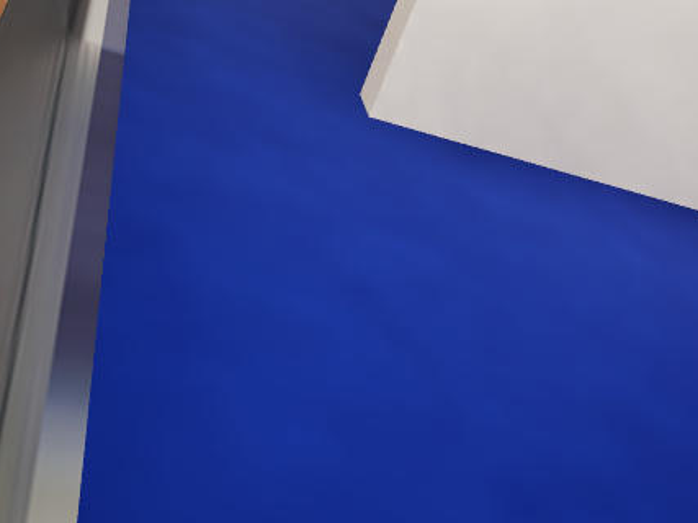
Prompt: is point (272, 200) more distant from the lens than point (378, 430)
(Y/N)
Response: Y

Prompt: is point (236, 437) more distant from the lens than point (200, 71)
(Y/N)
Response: N

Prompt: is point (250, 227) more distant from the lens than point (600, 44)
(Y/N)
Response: N

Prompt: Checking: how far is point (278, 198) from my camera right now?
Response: 342 mm

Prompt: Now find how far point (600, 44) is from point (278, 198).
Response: 184 mm

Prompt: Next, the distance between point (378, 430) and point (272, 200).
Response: 113 mm

